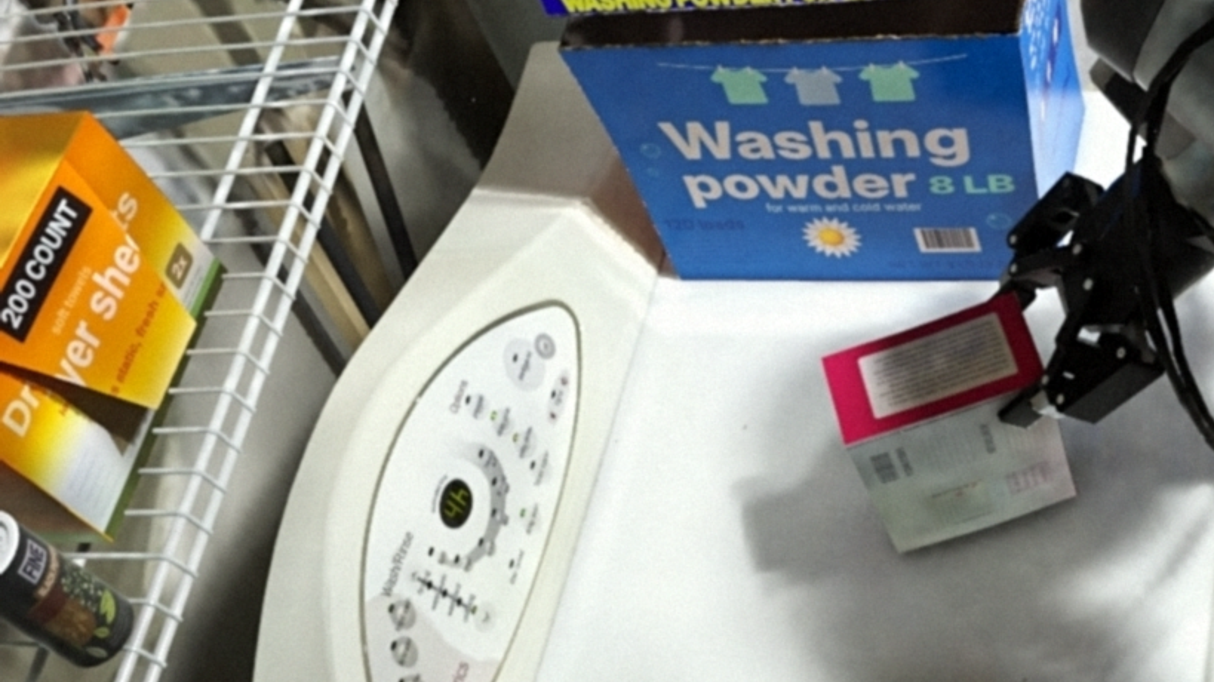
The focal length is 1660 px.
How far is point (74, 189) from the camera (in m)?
0.822
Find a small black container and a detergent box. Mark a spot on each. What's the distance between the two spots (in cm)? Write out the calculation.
Small black container: at (45, 578), depth ≈ 76.6 cm
Detergent box: at (900, 126), depth ≈ 105.5 cm
Offset across the image ≈ 49.7 cm
Depth offset = 105.5 - 76.6 = 28.9 cm
Total distance = sqrt(offset across the image^2 + depth offset^2) = sqrt(49.7^2 + 28.9^2) = 57.5 cm
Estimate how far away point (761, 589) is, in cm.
110.4
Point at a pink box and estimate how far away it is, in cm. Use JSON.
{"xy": [918, 469], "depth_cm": 99.0}
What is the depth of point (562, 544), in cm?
114.6
